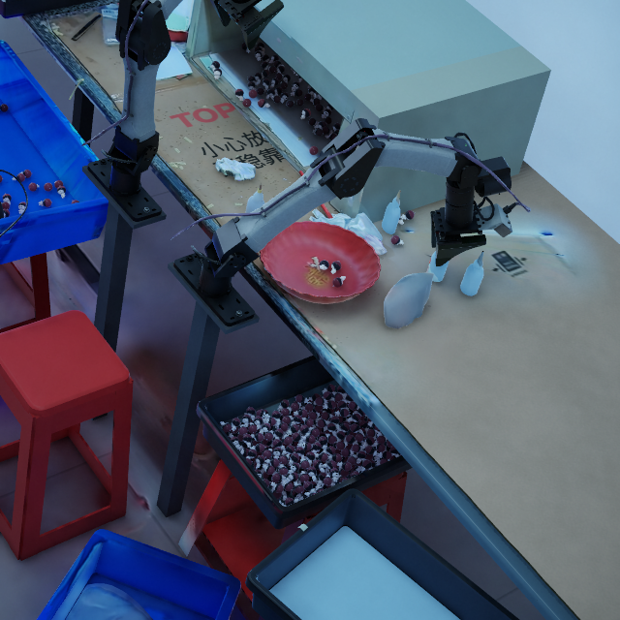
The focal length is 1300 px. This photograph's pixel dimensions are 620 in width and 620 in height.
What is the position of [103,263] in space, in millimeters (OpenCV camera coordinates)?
(-462, -105, 2905)

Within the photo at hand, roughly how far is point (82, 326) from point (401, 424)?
771 millimetres

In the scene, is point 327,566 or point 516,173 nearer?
point 327,566

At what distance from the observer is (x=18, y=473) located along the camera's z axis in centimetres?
275.8

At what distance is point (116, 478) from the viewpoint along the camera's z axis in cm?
292.5

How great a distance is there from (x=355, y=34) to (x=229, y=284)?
2.246 feet

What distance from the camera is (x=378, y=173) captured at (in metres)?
2.765

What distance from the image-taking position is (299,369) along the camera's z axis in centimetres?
274.4

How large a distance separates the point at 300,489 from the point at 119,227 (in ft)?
2.310

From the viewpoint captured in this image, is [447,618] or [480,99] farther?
[480,99]

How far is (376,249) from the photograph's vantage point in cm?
277.7

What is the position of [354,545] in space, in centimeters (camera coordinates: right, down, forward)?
(8.6, 45.8, 252.6)

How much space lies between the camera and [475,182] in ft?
8.361

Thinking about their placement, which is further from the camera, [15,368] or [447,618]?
[15,368]

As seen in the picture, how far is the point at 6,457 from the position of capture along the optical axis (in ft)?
10.117

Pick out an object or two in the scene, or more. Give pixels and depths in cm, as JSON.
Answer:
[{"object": "black tray", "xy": [467, 605], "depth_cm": 242.8}]

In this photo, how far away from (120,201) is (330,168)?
0.518 m

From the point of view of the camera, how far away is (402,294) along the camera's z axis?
2.606 metres
